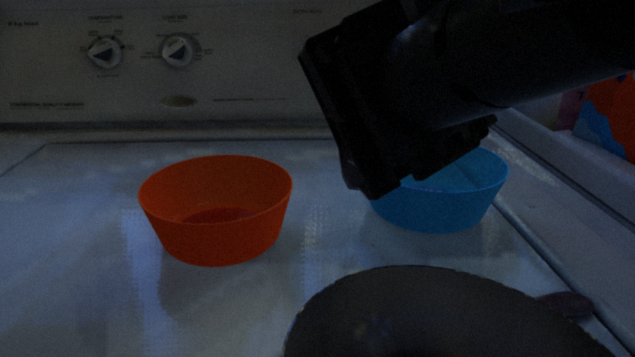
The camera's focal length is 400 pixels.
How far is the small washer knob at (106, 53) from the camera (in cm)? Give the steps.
Real size: about 3.9 cm
Opposite edges: (96, 43), (117, 64)
Size in pixels = sqrt((117 - 96)^2 + (64 - 43)^2) = 30 px
Distance = focal length * real size / size in pixels = 400 * 3.9 / 30 = 52.0 cm
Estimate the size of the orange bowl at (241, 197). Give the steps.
Real size: about 10.0 cm
Opposite edges: (143, 211), (285, 211)
Size in pixels = 285 - 143 = 142 px
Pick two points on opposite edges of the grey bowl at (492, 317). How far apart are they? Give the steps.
Real size: about 11.9 cm
Opposite edges: (287, 332), (588, 332)
Size in pixels = 588 - 287 = 301 px
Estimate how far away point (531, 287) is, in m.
0.269
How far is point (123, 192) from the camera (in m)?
0.403
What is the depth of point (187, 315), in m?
0.254
